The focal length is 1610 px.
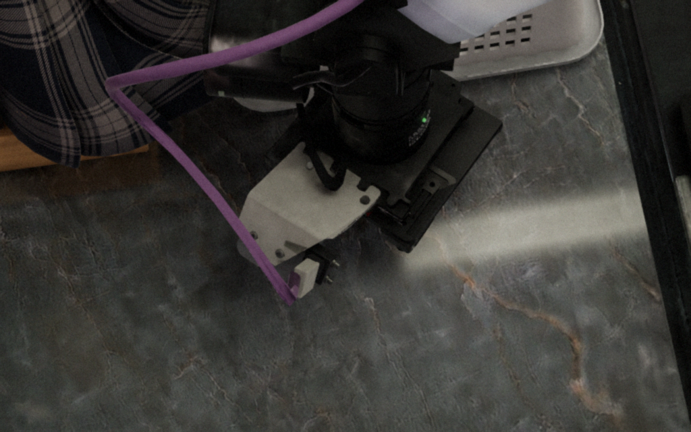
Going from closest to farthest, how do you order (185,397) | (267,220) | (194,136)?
1. (267,220)
2. (185,397)
3. (194,136)

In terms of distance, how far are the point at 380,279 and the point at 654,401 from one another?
0.191 m

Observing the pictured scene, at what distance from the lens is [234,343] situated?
1.035m

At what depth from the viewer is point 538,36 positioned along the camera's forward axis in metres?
1.083

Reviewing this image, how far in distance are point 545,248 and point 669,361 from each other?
108mm

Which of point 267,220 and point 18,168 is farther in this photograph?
point 18,168

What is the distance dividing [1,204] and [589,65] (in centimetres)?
40.9

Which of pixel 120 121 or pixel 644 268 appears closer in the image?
pixel 120 121

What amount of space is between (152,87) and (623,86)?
346 mm

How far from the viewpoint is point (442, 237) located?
41.58 inches

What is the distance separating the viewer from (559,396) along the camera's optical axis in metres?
1.014

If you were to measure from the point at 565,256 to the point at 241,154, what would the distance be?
22.7cm

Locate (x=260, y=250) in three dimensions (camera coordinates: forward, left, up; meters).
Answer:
(0.874, 0.046, -0.019)

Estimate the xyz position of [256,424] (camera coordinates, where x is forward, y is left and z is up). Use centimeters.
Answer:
(101.5, 5.6, -13.1)

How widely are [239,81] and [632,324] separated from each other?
320mm

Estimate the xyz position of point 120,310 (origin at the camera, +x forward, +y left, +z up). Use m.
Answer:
(1.046, 0.147, -0.061)

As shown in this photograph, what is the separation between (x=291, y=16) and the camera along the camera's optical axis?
0.851m

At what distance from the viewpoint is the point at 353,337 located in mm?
1033

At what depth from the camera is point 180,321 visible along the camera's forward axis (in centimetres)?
104.2

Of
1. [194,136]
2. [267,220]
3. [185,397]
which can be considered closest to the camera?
[267,220]

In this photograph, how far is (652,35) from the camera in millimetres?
1103

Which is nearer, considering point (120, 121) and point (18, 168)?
point (120, 121)

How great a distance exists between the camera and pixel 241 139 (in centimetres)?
108.8
